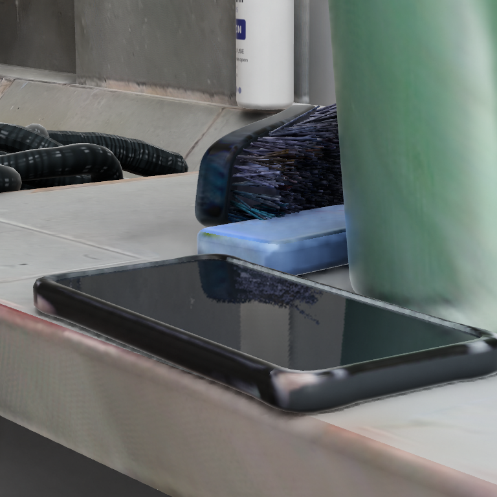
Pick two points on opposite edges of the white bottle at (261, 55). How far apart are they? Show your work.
True size ≈ 4.5 cm
Opposite edges: (236, 55), (293, 55)
Size in the image = 293 - 236 = 57 px
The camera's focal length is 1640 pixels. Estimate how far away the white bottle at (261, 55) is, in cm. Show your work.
Distance from the camera = focal length × true size / size in the image = 1640 × 4.5 / 57 = 129.5 cm
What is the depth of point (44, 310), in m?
0.618
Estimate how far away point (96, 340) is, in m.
0.585
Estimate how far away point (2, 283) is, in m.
0.678
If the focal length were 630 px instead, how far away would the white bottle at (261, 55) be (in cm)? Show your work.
Distance from the camera = focal length × true size / size in the image = 630 × 4.5 / 57 = 49.7 cm
